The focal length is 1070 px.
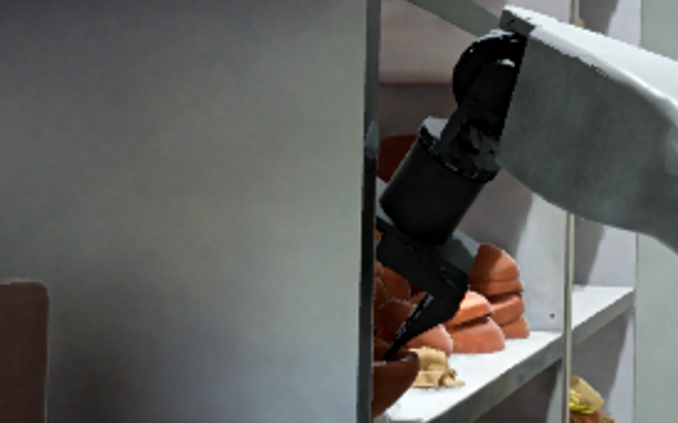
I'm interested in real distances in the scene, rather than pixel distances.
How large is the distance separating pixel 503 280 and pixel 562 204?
0.615 meters

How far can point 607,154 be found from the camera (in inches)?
22.69

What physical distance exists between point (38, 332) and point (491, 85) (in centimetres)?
31.4

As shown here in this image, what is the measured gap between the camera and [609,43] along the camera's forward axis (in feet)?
2.105

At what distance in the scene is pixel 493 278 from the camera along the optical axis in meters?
1.203

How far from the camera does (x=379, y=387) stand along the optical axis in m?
0.731

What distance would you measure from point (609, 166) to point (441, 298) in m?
0.189

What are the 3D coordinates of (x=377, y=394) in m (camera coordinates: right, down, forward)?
(0.027, 0.125, 0.735)

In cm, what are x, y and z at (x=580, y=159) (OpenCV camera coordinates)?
(13.5, -2.9, 59.2)

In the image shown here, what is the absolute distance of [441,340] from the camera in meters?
1.040

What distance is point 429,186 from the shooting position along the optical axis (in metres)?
0.708

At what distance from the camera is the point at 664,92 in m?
0.558

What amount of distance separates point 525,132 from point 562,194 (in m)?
0.051

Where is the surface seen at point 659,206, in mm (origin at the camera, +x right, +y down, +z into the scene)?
(168, -2, 551)

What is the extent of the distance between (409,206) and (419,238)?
0.024 meters

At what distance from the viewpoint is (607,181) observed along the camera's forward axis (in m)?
0.578

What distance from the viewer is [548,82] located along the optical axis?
61.5cm

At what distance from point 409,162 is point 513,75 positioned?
0.099m
